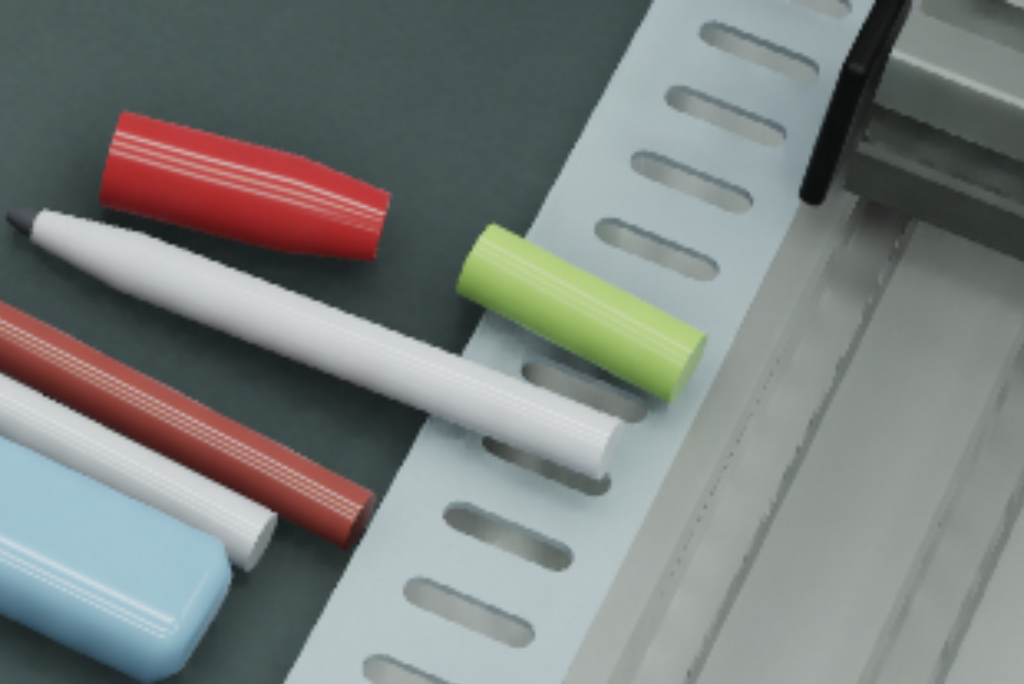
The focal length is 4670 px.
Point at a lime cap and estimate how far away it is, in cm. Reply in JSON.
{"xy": [507, 285], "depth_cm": 64.9}
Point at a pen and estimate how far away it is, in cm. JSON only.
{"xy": [289, 318], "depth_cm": 64.6}
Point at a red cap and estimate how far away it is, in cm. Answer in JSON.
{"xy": [262, 216], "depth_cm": 65.7}
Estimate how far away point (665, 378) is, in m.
0.644
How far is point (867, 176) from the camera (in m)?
0.672
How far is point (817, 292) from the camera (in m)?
0.677
